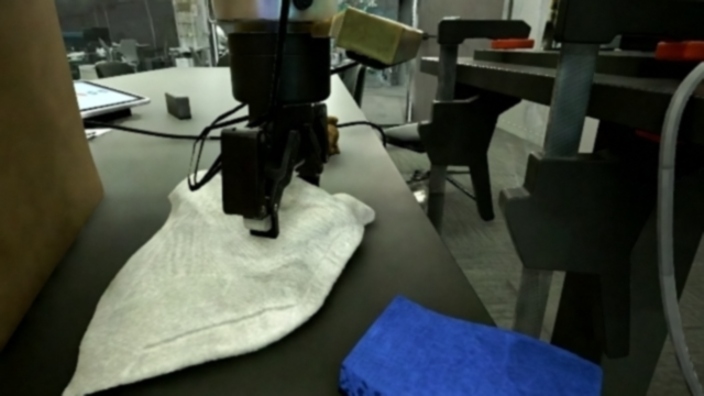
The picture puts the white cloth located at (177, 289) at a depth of 10 in.
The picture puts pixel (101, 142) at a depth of 28 in.
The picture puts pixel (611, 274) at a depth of 10 in.
